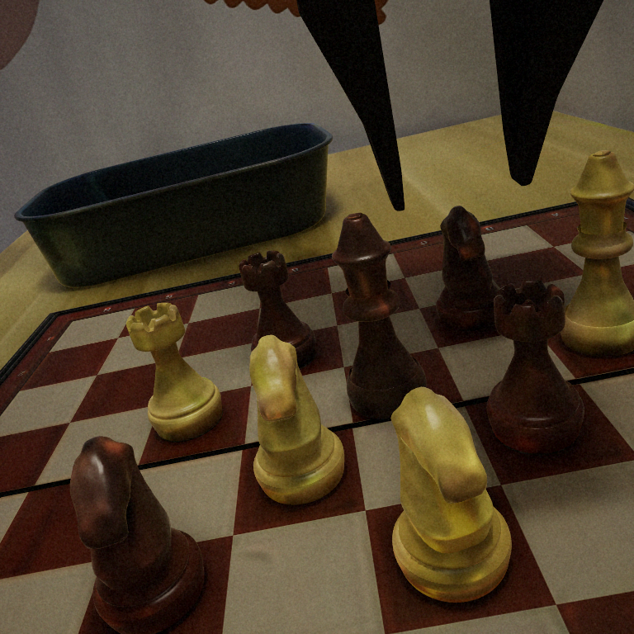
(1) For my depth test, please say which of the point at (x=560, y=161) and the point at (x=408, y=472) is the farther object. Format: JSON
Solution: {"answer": "point at (x=560, y=161)"}
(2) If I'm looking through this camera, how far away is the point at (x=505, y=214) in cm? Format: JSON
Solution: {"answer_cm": 40}
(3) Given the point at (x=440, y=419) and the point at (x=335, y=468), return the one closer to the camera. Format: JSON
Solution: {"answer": "point at (x=440, y=419)"}
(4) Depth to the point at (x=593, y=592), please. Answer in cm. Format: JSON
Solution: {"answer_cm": 12}
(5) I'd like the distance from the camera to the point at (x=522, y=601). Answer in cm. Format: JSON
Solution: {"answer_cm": 12}
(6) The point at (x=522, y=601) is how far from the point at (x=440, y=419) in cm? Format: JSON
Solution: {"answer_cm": 4}
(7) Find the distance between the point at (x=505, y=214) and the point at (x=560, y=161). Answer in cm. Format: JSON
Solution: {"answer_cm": 12}
